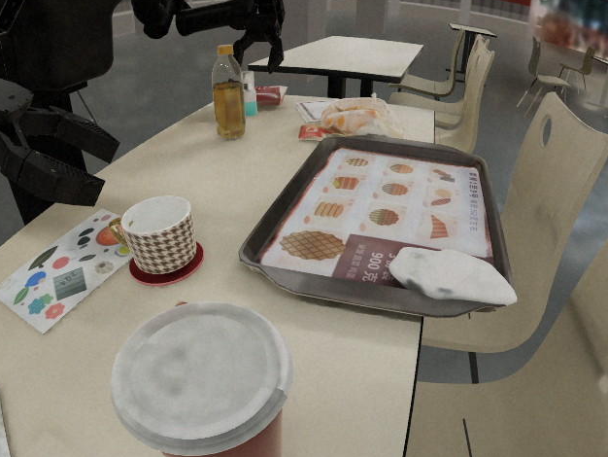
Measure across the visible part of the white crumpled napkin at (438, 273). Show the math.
Real size ≈ 11.8 cm
Edge pixels: (389, 269), (505, 279)
Apparent size = √((505 - 389)² + (279 - 269)²) = 116 px
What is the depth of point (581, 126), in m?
0.636
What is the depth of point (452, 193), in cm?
57.3
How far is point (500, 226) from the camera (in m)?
0.471
